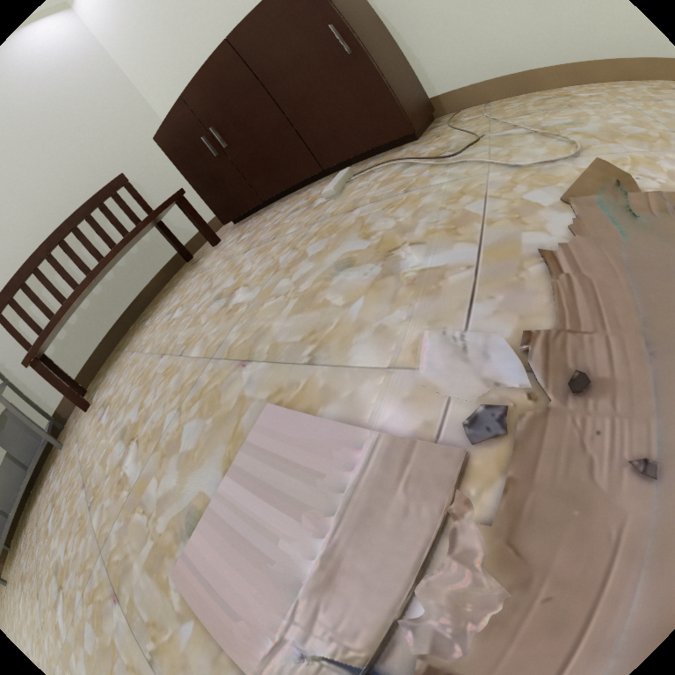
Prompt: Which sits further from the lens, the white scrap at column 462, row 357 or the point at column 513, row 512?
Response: the white scrap at column 462, row 357

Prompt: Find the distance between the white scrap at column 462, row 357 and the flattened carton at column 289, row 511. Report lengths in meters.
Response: ~0.226 metres

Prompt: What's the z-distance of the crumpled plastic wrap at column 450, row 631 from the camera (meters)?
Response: ~0.124 metres

